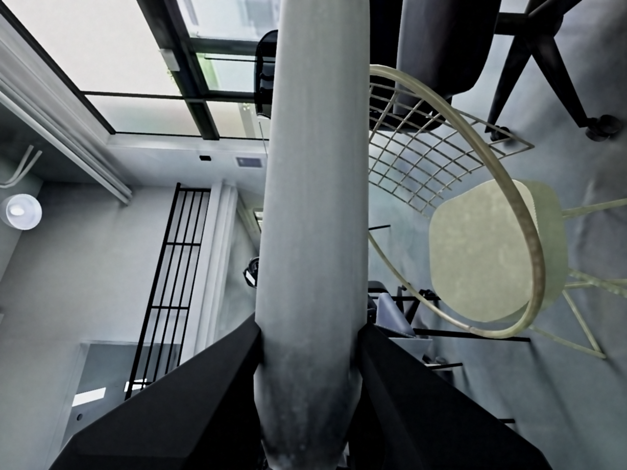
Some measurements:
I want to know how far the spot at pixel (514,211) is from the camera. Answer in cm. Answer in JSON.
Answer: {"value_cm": 30.3}
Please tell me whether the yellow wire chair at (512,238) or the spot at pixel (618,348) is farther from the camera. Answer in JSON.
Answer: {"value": "spot at pixel (618,348)"}
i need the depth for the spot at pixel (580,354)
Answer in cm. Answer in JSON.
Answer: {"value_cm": 78.4}
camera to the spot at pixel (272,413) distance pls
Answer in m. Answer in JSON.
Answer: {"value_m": 0.077}
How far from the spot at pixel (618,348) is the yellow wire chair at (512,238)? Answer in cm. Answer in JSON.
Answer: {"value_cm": 56.7}
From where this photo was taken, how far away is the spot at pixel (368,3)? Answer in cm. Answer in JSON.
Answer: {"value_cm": 10.8}
